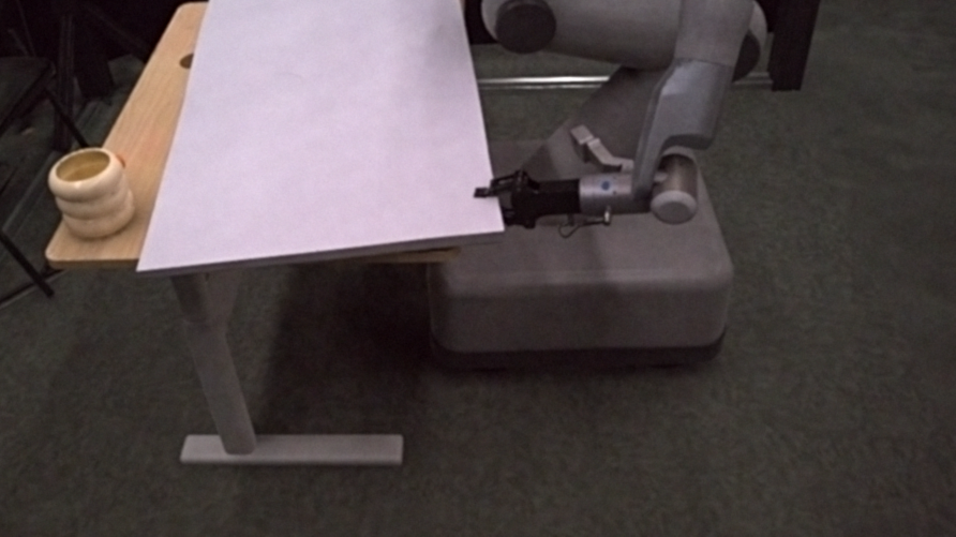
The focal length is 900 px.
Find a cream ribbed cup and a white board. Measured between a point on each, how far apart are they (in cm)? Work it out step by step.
Cream ribbed cup: pixel (92, 199), depth ~ 126.4 cm
White board: pixel (375, 159), depth ~ 134.9 cm
Difference across the image ~ 40.0 cm
Depth difference = 134.9 - 126.4 = 8.5 cm
Total distance = sqrt(difference across the image**2 + depth difference**2) = sqrt(40.0**2 + 8.5**2) = 40.9 cm
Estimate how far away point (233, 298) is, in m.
1.698
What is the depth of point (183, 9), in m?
1.878
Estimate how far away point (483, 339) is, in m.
1.729
